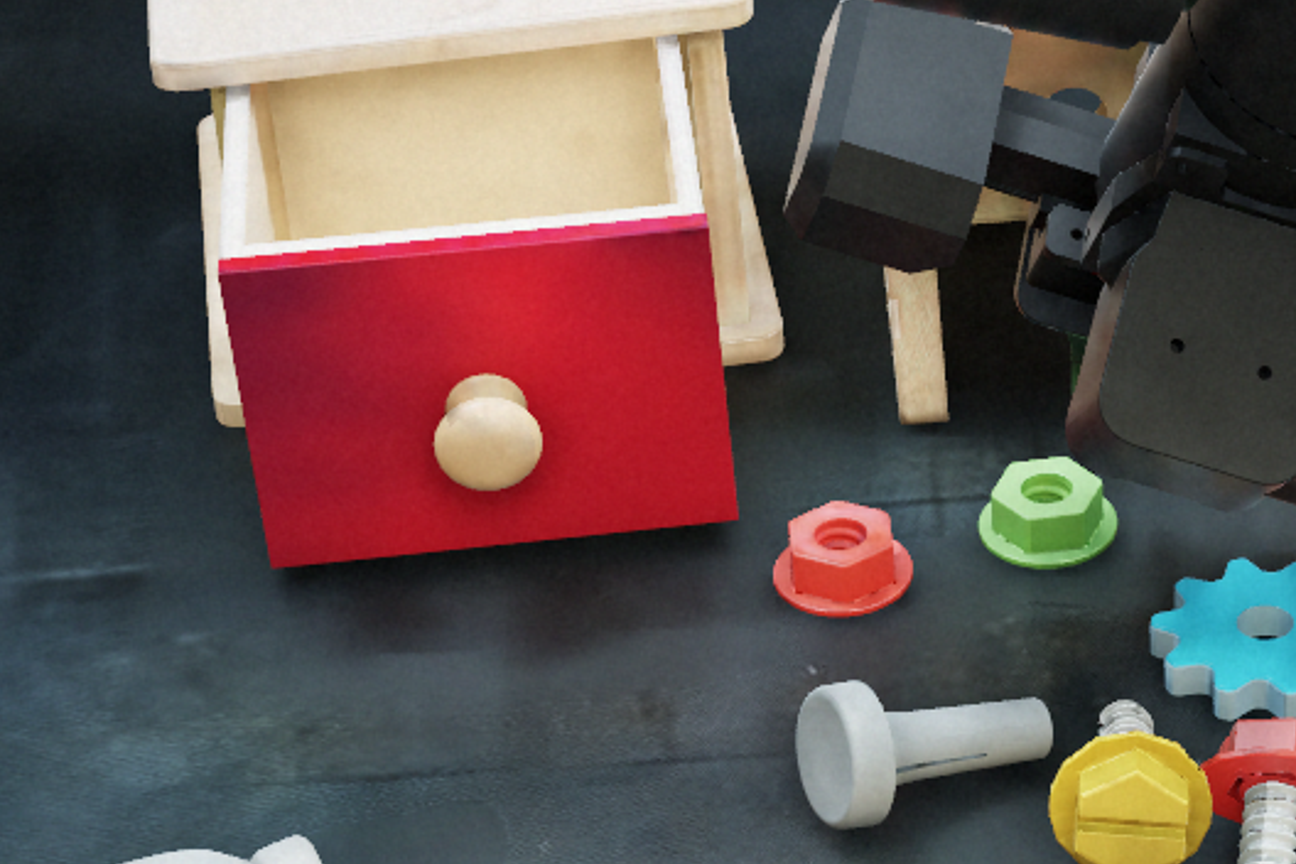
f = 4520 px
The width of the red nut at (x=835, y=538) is 3.3 cm.
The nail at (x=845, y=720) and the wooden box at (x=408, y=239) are 16.2 cm apart.
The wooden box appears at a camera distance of 106.6 cm.
